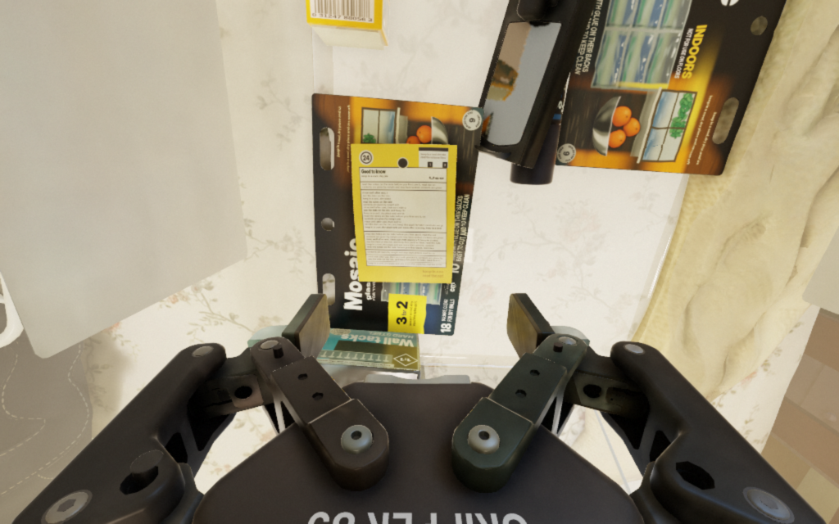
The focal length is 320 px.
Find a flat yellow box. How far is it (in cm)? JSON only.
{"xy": [393, 175], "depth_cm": 24.3}
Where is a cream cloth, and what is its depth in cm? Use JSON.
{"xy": [780, 47], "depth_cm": 21.9}
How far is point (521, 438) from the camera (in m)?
0.07
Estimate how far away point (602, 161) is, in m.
0.26
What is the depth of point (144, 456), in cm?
6.6
